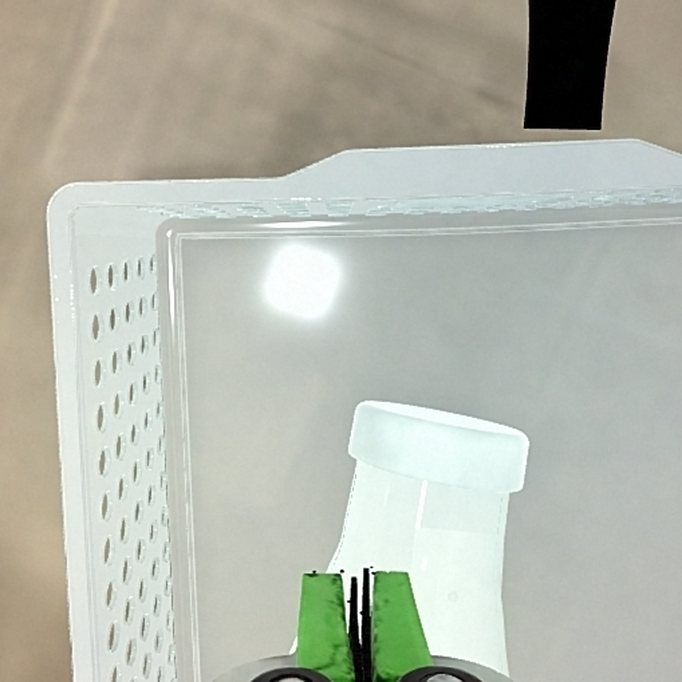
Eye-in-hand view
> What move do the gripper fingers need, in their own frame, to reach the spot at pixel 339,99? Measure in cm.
0.1 centimeters to the left, 12.4 centimeters up and 11.3 centimeters forward.
